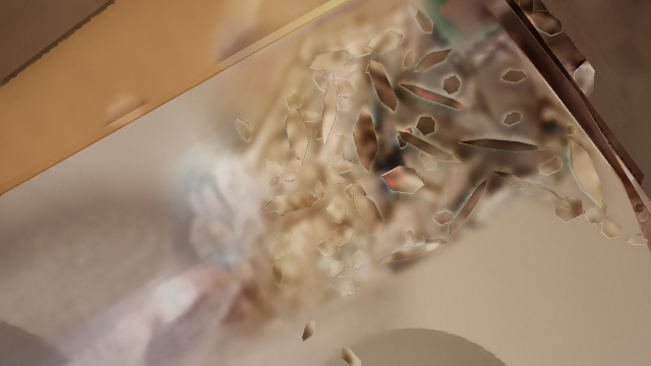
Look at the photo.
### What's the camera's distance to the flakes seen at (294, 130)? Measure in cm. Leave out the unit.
32.7

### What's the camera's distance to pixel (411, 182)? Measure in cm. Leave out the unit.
32.4

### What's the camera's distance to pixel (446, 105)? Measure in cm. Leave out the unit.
32.4

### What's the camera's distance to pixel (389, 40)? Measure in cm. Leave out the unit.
32.6

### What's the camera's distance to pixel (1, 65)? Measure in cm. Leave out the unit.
29.3

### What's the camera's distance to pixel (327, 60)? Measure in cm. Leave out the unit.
32.7

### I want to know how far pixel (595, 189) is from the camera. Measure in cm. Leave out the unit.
32.1

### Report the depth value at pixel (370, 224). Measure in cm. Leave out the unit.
32.5

